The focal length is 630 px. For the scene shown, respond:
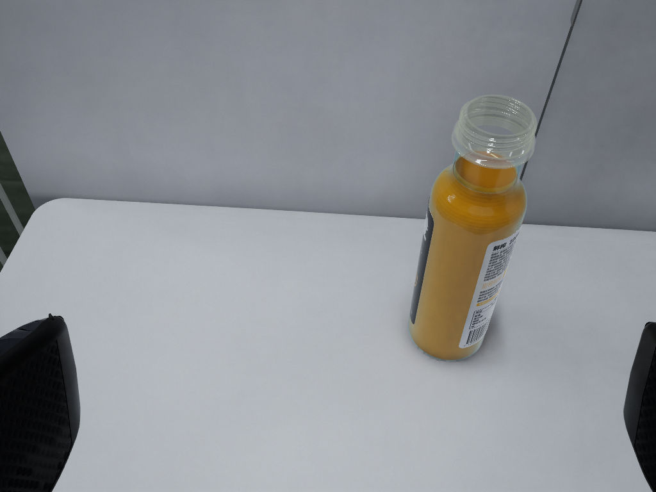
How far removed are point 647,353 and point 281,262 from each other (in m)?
0.39

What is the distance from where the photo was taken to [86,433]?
393 mm

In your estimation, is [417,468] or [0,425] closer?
[0,425]

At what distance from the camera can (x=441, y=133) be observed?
0.45 meters

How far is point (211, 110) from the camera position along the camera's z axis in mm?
456

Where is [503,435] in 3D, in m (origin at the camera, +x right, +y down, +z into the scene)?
(0.110, 0.119, 0.394)

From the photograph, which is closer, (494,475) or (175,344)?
(494,475)

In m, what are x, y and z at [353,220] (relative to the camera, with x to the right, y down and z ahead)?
(0.021, -0.021, 0.519)

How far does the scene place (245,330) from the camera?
1.463 feet

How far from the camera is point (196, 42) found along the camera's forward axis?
41.7 centimetres

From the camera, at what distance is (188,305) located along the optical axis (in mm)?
460

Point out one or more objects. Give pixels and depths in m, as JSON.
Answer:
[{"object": "orange juice bottle", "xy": [466, 291], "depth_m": 0.371}]

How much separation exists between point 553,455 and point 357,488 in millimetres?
123

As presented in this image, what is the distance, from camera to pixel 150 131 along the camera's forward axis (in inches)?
18.72

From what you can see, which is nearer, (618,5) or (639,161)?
(618,5)

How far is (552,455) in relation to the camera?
386mm

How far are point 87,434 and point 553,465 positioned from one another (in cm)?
28.8

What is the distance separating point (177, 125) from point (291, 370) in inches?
7.86
